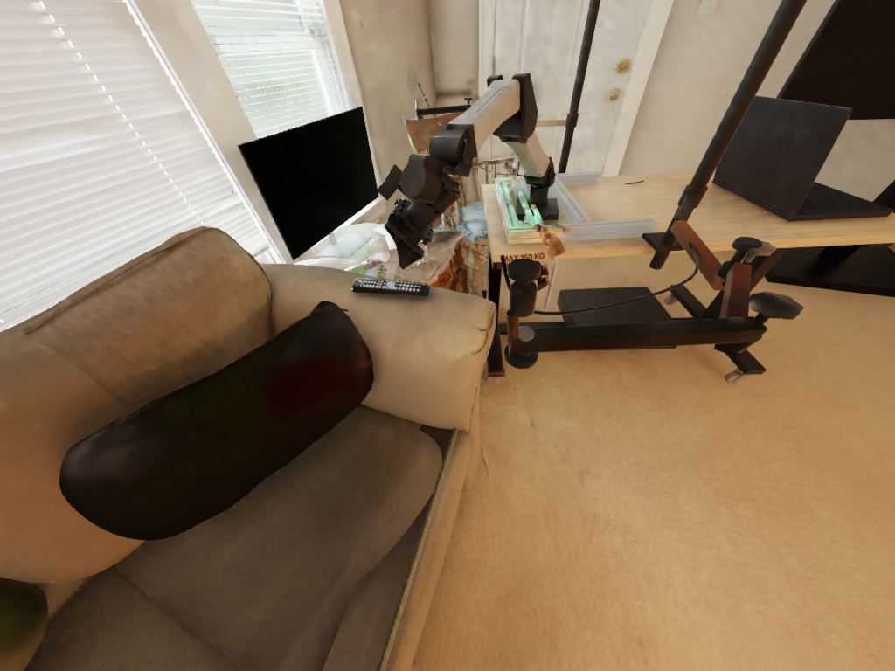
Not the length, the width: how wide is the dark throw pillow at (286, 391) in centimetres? 25.1
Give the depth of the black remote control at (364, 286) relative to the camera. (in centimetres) 72.4
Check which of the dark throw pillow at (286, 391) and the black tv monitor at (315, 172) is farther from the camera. black tv monitor
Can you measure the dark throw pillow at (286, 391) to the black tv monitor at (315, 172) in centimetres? 84.1
